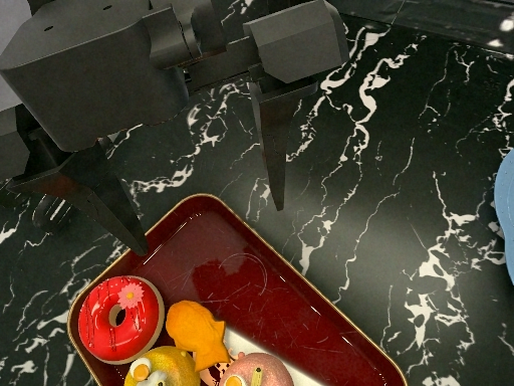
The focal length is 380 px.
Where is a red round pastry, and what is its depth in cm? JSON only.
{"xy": [94, 310], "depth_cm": 30.1}
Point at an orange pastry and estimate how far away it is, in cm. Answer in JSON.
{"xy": [185, 328], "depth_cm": 29.4}
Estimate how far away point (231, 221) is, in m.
0.34
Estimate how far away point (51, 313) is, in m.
0.34
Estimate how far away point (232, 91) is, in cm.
41.9
